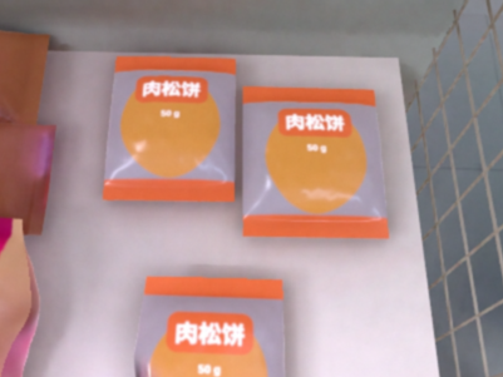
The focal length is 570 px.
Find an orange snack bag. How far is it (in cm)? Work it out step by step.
Pixel: (177, 158)
Edges: (109, 128), (234, 129)
Size in the image = sqrt((234 - 109)^2 + (129 - 128)^2) = 125 px
True size: about 10.7 cm
Depth = focal length * true size / size in the image = 570 * 10.7 / 125 = 48.8 cm
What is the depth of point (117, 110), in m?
0.487
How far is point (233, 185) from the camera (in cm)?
47.8
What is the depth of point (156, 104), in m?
0.480
